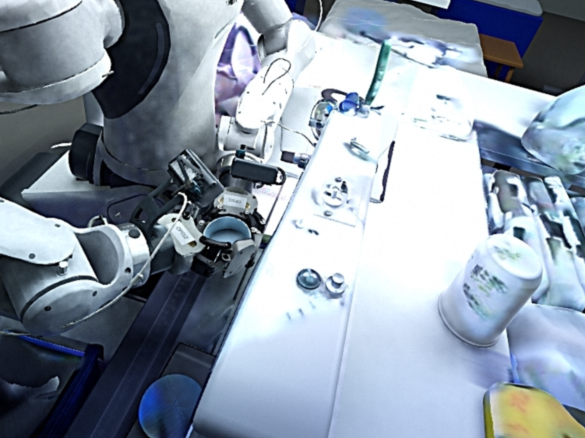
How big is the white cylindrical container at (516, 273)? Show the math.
Actual size ≈ 17.4 cm
Edges: (454, 336), (524, 243)
Size in the image = √((524 − 454)² + (336 − 243)²) = 116 px
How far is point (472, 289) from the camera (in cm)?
62.1
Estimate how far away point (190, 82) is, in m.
0.688
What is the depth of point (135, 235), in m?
0.490
